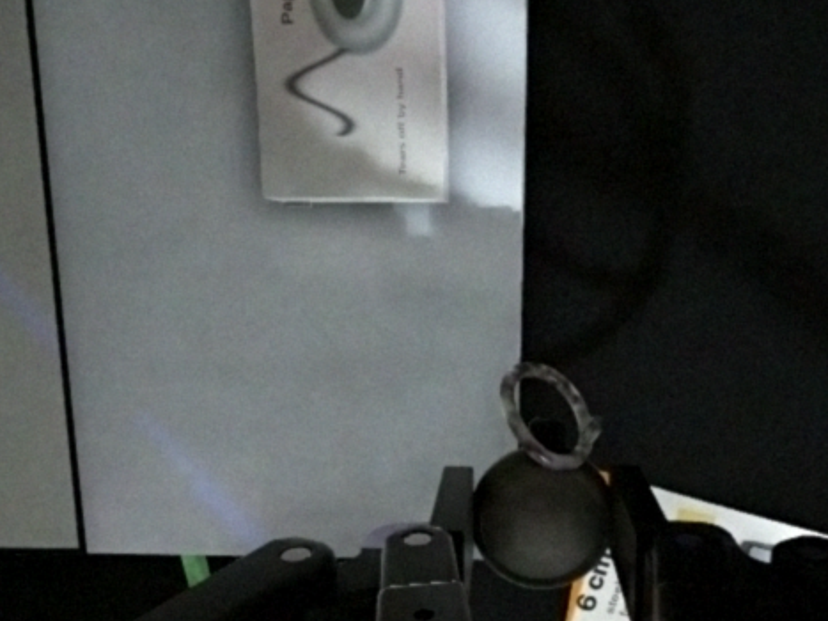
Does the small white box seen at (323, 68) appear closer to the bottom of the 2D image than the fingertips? no
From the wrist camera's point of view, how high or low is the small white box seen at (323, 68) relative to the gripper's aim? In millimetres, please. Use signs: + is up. +107
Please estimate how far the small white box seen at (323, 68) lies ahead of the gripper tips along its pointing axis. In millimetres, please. 31
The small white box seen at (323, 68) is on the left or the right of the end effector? left
